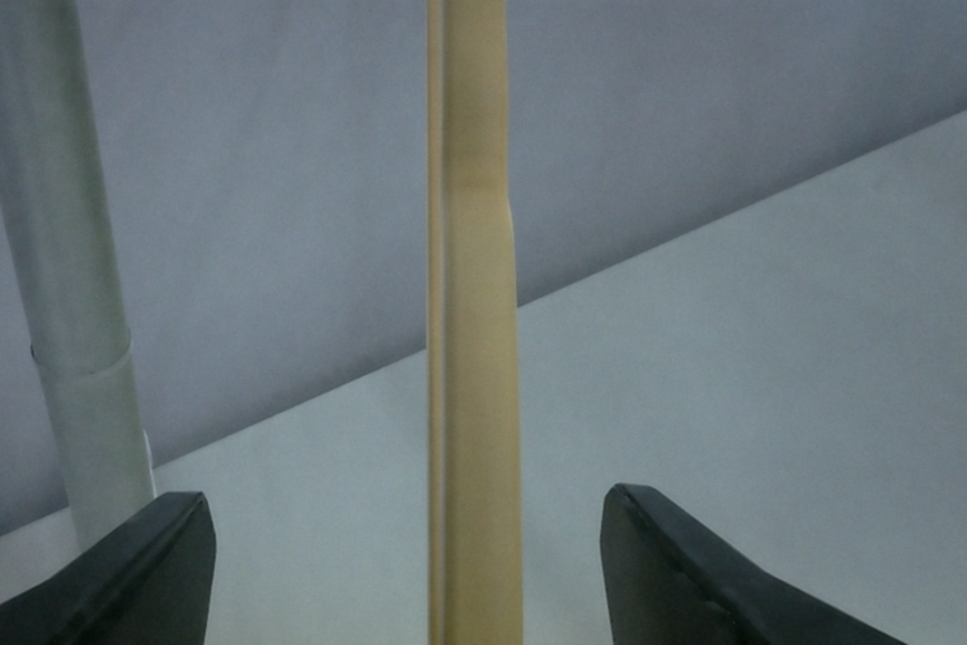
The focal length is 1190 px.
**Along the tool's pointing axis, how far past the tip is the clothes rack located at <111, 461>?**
9.3 centimeters forward.

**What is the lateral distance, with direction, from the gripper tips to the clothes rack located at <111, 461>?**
Something like 7.0 centimeters left.

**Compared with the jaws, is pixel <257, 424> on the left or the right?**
Easy: left.

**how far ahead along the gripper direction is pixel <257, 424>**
Approx. 27.8 centimeters.

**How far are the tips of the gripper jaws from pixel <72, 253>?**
13.0 centimeters in a straight line.

